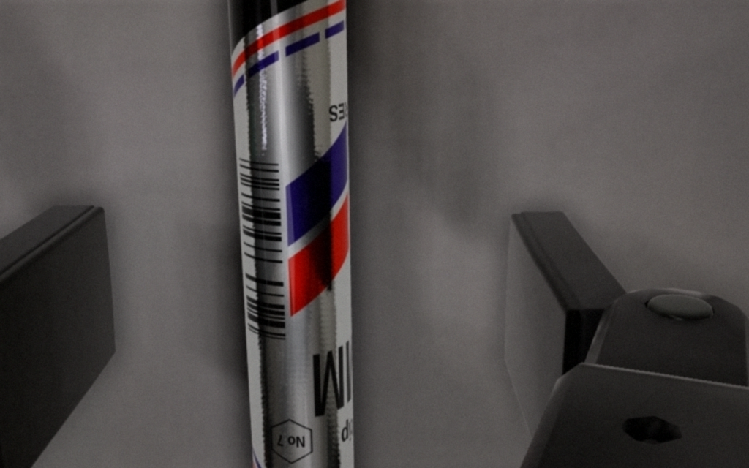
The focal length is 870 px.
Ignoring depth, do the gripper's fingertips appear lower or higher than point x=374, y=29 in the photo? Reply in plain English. The gripper's fingertips are lower in the photo.
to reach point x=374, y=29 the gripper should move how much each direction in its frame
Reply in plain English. Looks like 0.9 cm to the right, 3.3 cm up and 1.1 cm forward.
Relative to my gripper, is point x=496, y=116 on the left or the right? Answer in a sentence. That's right.
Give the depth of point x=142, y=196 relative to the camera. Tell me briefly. Estimated at 12.9 cm.
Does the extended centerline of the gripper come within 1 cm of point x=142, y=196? nope
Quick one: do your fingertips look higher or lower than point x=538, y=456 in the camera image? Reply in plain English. The fingertips are higher in the camera image.
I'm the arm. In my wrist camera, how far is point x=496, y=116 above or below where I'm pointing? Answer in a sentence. Jog 2.0 cm up.
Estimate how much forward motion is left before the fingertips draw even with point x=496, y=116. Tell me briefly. 1.1 cm more.
